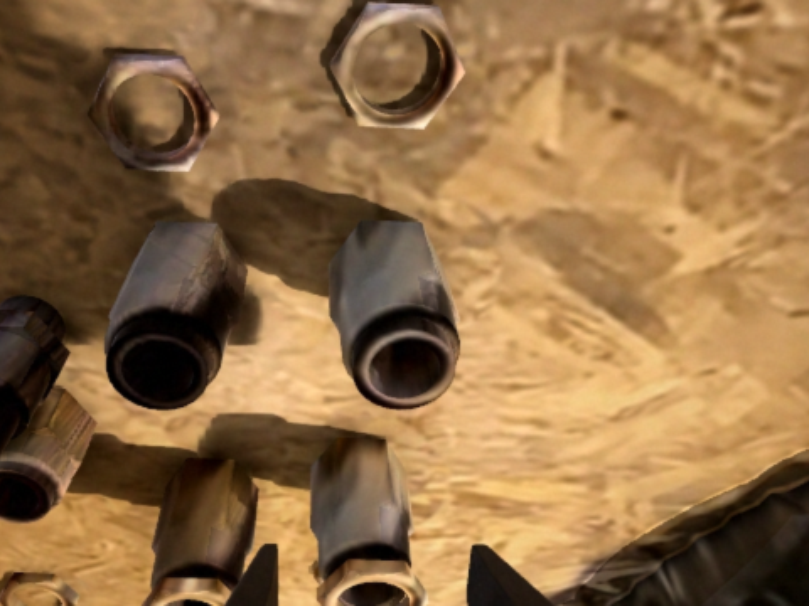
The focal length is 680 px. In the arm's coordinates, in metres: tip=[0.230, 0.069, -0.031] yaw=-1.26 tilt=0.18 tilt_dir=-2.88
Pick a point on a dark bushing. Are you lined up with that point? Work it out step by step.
Dark bushing: at (26, 340)
Going straight down, the gripper lands at: (357, 370)
Offset right in the picture ≈ -0.083 m
Offset up in the picture ≈ 0.026 m
Picture right, in the arm's axes = (cos(yaw), sin(yaw)) = (cos(-1.26), sin(-1.26)) = (0.306, -0.952)
Picture up, in the arm's axes = (-sin(yaw), cos(yaw)) = (0.952, 0.306)
Move = offset right × picture right + offset up × picture up = -0.083 × (0.306, -0.952) + 0.026 × (0.952, 0.306) = (-0.001, 0.087) m
New position = tip + move = (0.230, 0.069) + (-0.001, 0.087) = (0.229, 0.156) m
Distance to move = √((-0.001)² + 0.087²) = 0.087 m
Lined up (within 0.02 m)? 0.087 ≥ 0.02, so no
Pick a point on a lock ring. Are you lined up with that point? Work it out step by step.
Lock ring: at (427, 108)
Going straight down, the gripper lands at: (357, 370)
Offset right in the picture ≈ 0.011 m
Offset up in the picture ≈ 0.077 m
Picture right, in the arm's axes = (cos(yaw), sin(yaw)) = (cos(-1.26), sin(-1.26)) = (0.306, -0.952)
Picture up, in the arm's axes = (-sin(yaw), cos(yaw)) = (0.952, 0.306)
Move = offset right × picture right + offset up × picture up = 0.011 × (0.306, -0.952) + 0.077 × (0.952, 0.306) = (0.077, 0.013) m
New position = tip + move = (0.230, 0.069) + (0.077, 0.013) = (0.307, 0.082) m
Distance to move = √(0.077² + 0.013²) = 0.078 m
Lined up (within 0.02 m)? 0.078 ≥ 0.02, so no
